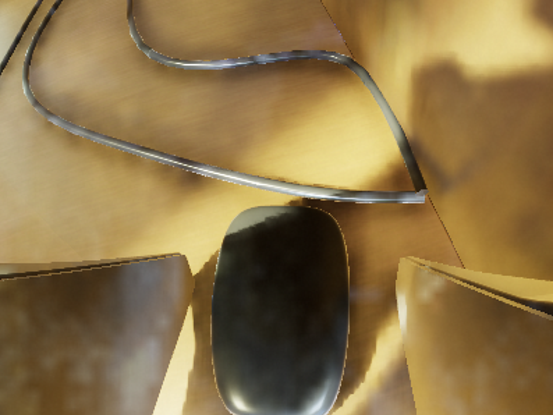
Input: whats closer to the camera pixel <413, 138> or the key fob near <305, 340>
A) the key fob near <305, 340>
B) pixel <413, 138>
Output: A) the key fob near <305, 340>
Input: whats closer to the camera pixel <102, 67> or pixel <283, 322>
A) pixel <283, 322>
B) pixel <102, 67>
Output: A) pixel <283, 322>
Input: whats closer to the camera pixel <163, 407> or pixel <290, 127>
A) pixel <163, 407>
B) pixel <290, 127>
Output: A) pixel <163, 407>
Input: Find the distance between pixel <116, 223> and the camera.
A) 0.057 m
B) 0.259 m
C) 0.122 m
D) 0.027 m
Output: C) 0.122 m
